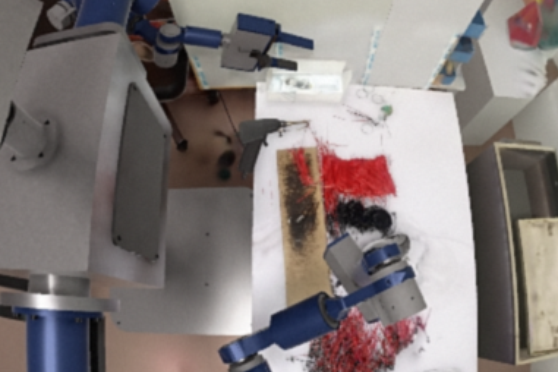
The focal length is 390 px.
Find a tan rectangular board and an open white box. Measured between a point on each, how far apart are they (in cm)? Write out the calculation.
Tan rectangular board: at (298, 271), depth ~ 93.5 cm
Open white box: at (312, 75), depth ~ 100.7 cm
Offset across the image ~ 52.3 cm
Depth offset = 100.7 - 93.5 = 7.2 cm
Total distance = sqrt(offset across the image**2 + depth offset**2) = sqrt(52.3**2 + 7.2**2) = 52.8 cm
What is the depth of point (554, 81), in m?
1.386
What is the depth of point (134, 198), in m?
0.461
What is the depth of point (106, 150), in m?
0.384
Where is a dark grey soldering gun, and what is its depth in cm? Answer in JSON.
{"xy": [252, 138], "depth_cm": 99.1}
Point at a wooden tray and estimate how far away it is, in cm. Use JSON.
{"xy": [542, 267], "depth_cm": 103.4}
